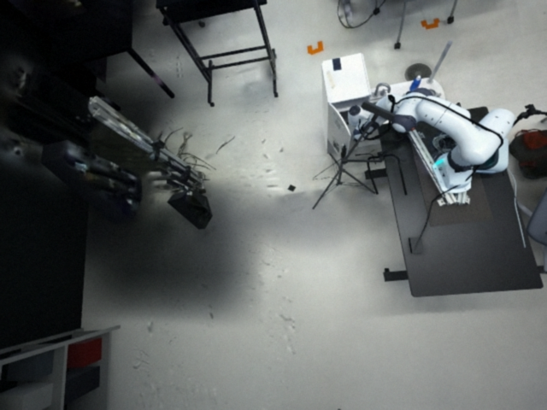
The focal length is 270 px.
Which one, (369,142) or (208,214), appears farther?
(208,214)

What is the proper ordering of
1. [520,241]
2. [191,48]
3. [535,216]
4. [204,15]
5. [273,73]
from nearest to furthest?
[520,241] → [535,216] → [204,15] → [191,48] → [273,73]

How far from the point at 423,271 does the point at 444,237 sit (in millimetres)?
214

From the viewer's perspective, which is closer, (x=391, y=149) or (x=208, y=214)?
(x=391, y=149)

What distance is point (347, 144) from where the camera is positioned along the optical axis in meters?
1.676

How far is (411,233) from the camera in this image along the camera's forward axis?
4.743 feet

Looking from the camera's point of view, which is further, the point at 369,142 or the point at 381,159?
the point at 369,142

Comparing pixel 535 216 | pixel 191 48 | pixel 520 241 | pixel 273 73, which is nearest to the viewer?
pixel 520 241

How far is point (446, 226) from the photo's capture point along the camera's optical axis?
142.0cm

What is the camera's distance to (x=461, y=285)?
134.9 centimetres

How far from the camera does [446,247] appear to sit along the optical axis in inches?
55.07

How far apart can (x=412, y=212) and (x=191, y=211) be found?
1.681 m

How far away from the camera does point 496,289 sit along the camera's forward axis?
131.6 centimetres

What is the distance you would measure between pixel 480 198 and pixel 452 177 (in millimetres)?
246

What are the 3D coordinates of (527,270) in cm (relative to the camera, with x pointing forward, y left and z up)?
(130.8, -125.4, -32.2)

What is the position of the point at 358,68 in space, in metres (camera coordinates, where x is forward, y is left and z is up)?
(1.638, -0.525, 0.842)

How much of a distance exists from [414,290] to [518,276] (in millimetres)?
491

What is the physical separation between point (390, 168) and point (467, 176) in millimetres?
371

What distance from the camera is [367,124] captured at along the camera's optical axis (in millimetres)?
1485

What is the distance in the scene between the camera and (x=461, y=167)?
4.196 ft

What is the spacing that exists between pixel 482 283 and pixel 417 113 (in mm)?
914

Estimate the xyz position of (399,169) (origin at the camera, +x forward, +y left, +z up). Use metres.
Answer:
(1.524, -0.724, 0.204)

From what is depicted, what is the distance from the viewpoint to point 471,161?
1.083 meters
